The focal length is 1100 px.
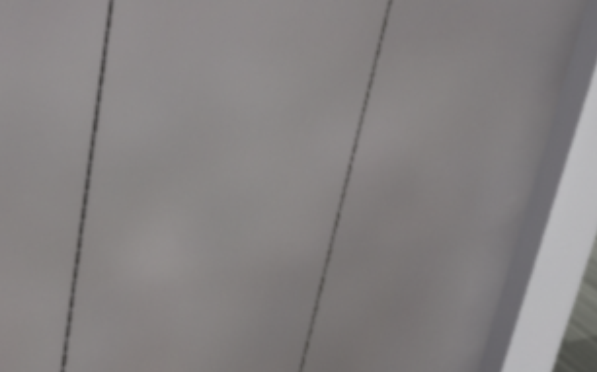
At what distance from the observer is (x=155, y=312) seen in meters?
1.513

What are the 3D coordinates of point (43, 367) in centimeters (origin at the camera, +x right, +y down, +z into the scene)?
(-33.7, 24.1, 145.6)

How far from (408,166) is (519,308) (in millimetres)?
439

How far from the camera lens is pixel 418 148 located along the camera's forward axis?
1633 mm

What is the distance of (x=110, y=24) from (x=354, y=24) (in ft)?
1.141

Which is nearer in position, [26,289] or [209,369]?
[26,289]

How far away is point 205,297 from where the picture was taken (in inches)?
60.95

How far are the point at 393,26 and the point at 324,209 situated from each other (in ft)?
0.929

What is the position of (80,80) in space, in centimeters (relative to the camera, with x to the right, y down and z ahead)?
(-25.6, -12.4, 128.0)

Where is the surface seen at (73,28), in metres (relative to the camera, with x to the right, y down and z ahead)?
(-0.258, -0.181, 1.241)

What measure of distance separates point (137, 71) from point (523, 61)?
0.640 meters

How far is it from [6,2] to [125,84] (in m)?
0.192

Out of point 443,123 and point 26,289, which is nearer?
point 26,289

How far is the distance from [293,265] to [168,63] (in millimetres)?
414

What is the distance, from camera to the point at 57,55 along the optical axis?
124.7cm

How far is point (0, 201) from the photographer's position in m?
1.296

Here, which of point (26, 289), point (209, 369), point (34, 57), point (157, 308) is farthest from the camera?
point (209, 369)

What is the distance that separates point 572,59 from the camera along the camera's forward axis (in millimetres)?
1731

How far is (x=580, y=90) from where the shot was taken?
1759mm

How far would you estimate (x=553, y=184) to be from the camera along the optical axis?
1.831 m

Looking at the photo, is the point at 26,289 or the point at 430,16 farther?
the point at 430,16

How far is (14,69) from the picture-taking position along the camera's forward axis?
1.225m

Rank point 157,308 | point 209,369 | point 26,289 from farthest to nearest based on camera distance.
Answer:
point 209,369
point 157,308
point 26,289
